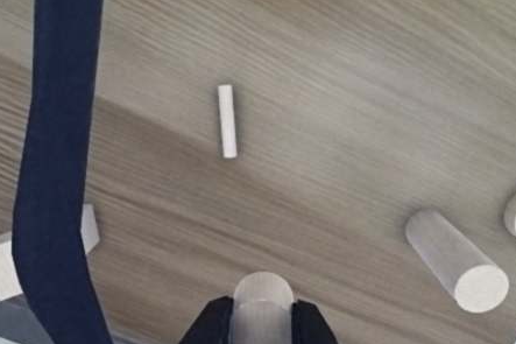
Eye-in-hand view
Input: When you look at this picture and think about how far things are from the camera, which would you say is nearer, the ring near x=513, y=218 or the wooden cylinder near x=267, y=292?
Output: wooden cylinder
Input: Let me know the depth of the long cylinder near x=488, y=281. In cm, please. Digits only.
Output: 23.6
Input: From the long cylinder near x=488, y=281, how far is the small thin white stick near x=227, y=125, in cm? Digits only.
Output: 18.2
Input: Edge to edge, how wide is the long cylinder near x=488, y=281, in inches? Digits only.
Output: 1.1
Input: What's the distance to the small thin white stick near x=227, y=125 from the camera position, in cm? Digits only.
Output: 28.9
